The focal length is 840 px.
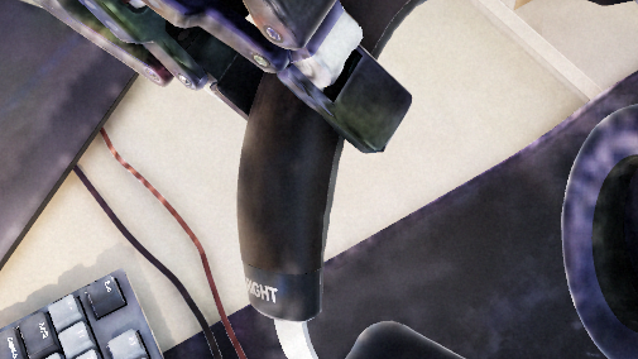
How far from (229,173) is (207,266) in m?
0.074

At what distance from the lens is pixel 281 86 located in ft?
0.796

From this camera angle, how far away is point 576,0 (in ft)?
2.084

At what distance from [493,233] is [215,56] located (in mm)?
324

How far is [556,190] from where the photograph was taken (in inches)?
22.01

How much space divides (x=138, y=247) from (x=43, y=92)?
14.2cm

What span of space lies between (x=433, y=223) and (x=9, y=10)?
36.1 cm

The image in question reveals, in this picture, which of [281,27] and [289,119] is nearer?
[281,27]

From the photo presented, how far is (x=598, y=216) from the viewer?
35.1 cm

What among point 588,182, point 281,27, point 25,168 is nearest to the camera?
point 281,27

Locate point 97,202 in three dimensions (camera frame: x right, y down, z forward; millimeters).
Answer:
(-148, 16, 563)

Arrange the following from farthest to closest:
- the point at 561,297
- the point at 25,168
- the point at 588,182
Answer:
the point at 25,168 > the point at 561,297 > the point at 588,182

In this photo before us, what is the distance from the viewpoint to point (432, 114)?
60.1cm

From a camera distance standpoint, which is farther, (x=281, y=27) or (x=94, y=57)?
(x=94, y=57)

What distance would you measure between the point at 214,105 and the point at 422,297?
20.9cm

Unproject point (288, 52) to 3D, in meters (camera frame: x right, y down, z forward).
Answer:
(-0.008, -0.033, 0.215)

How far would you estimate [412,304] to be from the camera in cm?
51.8

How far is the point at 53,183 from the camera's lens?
562 mm

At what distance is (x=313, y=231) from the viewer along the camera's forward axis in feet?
0.766

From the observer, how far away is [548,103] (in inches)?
23.75

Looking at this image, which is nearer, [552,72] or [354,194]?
[354,194]

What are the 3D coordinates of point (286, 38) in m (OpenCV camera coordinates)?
(-0.008, -0.033, 0.195)

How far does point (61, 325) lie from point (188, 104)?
0.197 meters
